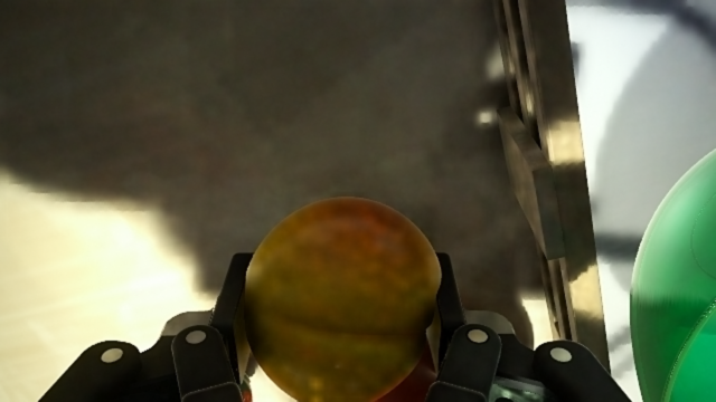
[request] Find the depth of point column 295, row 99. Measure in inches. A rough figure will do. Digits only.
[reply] 8
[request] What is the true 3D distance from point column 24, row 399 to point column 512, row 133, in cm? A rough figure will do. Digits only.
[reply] 25
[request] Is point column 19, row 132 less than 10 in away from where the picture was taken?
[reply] Yes
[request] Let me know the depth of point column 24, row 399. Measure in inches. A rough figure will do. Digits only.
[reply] 10
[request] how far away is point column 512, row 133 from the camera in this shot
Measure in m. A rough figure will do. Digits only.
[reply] 0.17
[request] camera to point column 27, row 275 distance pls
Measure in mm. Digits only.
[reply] 232
